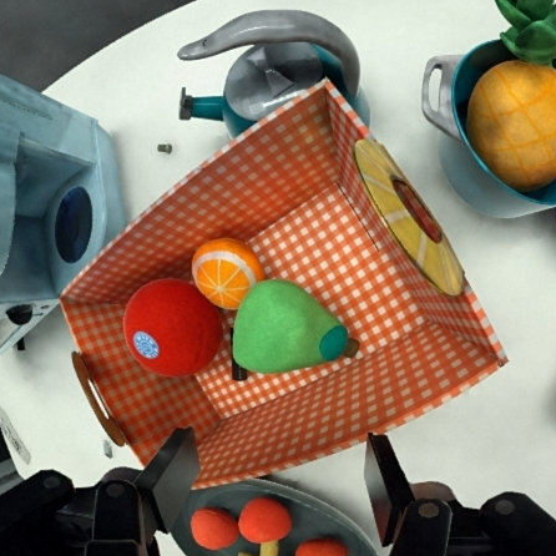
**Question:** How far is the orange toy pineapple @ x=517, y=139 away from the orange toy fruit @ x=225, y=281? Tell me briefly.
**Answer:** The distance is about 21.2 centimetres.

**Question:** How far is the red plush apple @ x=163, y=328 away from the teal kettle @ x=268, y=26? Tell me briefly.
**Answer:** The distance is about 19.8 centimetres.

**Question:** How far is pixel x=211, y=448 away from the green toy fruit @ x=271, y=329? Tell me briefly.
**Answer:** The distance is about 12.8 centimetres.

**Question:** How far is pixel x=483, y=257 away from pixel x=417, y=328? Tell me briefly.
**Answer:** The distance is about 7.8 centimetres.

**Question:** How far is pixel x=90, y=35 away from pixel x=510, y=252? Tell me briefly.
**Answer:** The distance is about 116.4 centimetres.

**Question:** How far is pixel x=470, y=66 away from pixel x=319, y=436? Tell me briefly.
**Answer:** The distance is about 25.4 centimetres.

**Question:** Find the distance between pixel x=483, y=257 and the camera. Tell me briefly.
**Answer:** The camera is 20.6 centimetres from pixel x=483, y=257.

**Question:** How far is the orange toy fruit @ x=225, y=281 from me, looking through this camera? Tell me briefly.
**Answer:** 22.0 centimetres, roughly.

